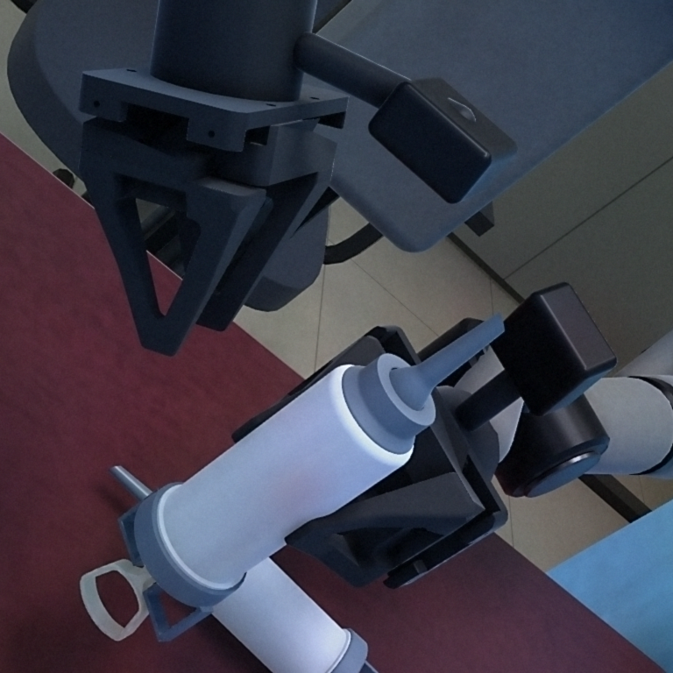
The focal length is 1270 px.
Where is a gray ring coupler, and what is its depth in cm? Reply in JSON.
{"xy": [361, 397], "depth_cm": 45.7}
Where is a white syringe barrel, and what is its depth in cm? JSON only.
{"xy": [208, 512], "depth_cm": 48.9}
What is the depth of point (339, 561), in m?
0.520
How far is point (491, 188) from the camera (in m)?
0.930
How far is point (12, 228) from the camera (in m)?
0.777
